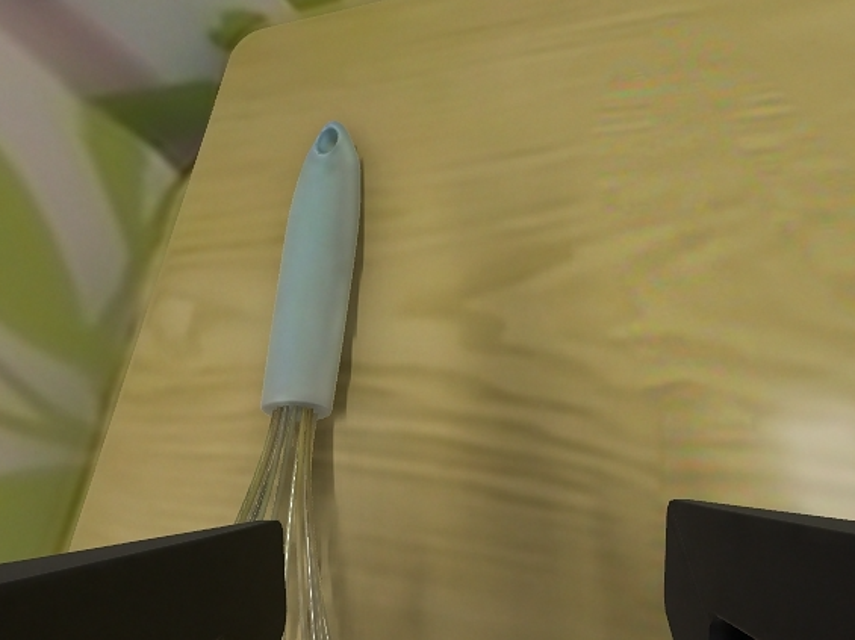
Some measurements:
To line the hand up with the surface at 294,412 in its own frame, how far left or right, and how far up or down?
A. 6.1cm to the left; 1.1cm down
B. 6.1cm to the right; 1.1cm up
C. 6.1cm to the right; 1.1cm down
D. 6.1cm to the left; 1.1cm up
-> A
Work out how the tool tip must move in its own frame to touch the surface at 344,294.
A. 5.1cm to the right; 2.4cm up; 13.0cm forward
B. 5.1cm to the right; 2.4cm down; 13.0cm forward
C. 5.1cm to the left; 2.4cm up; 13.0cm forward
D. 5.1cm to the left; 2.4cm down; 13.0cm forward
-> C
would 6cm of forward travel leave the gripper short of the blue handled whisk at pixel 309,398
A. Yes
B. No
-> A
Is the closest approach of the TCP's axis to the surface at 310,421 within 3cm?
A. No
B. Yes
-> A
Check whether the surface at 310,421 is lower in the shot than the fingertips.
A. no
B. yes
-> A
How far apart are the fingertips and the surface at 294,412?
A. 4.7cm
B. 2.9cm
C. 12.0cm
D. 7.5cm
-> C
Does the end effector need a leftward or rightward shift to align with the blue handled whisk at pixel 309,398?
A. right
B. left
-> B
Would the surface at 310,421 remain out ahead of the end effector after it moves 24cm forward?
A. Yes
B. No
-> B
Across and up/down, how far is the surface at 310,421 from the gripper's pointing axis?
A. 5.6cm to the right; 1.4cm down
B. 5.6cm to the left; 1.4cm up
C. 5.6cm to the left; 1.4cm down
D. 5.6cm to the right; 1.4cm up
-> C
